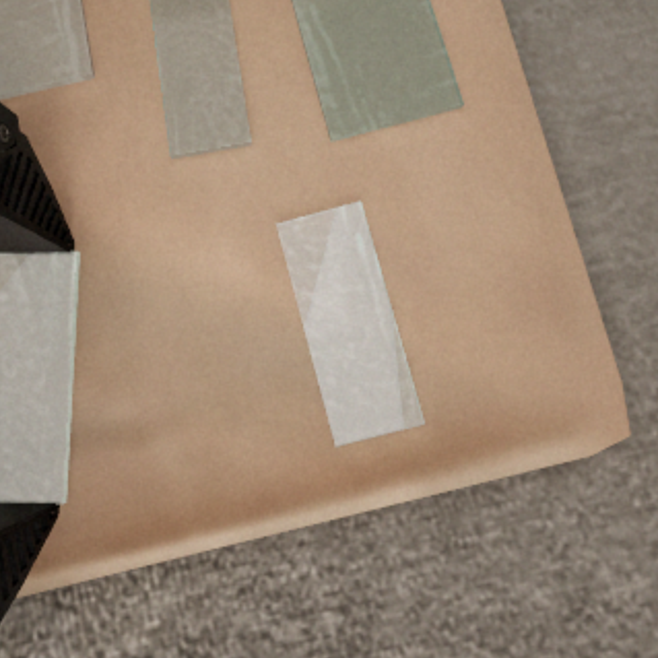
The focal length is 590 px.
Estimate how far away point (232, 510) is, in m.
0.177
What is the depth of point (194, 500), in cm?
17.8
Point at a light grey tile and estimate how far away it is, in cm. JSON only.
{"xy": [27, 302], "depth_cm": 18.9}
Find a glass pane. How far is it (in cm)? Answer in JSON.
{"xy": [390, 60], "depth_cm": 19.3}
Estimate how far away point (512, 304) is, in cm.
18.1
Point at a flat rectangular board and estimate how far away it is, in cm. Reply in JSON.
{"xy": [504, 300], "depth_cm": 18.1}
